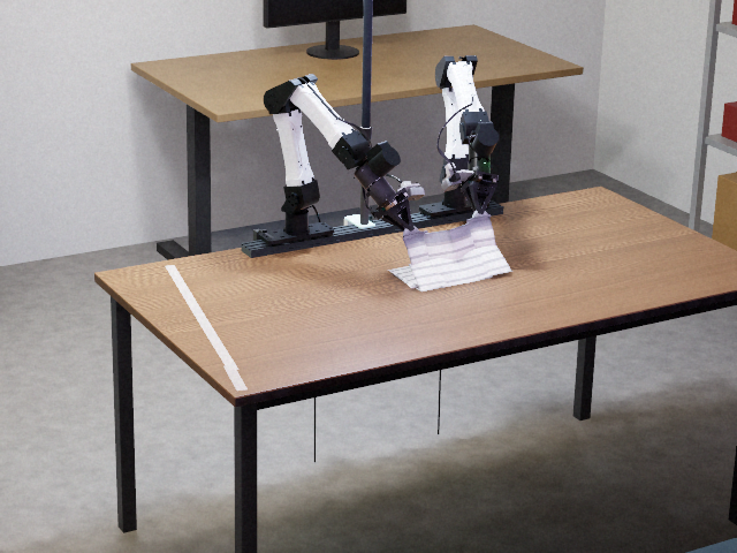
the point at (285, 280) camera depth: 4.48 m.
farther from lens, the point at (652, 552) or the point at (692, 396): The point at (692, 396).
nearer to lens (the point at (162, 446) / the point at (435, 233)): The point at (435, 233).
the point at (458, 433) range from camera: 5.33 m.
